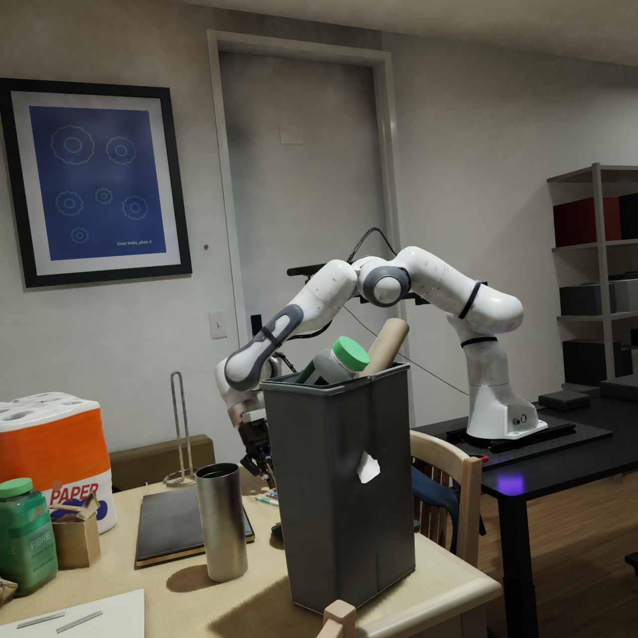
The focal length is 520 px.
Need depth of point column 484, row 447 from the camera. Use feet. Leave out the unit.
4.7
Estimate how far from the lens the steel tumbler at column 224, row 509 is. Use feet. Leave out the unit.
3.0
Say how far the small carton at column 75, row 553 is from the silver holder at column 183, row 470. Use feet. Leave out the unit.
1.5
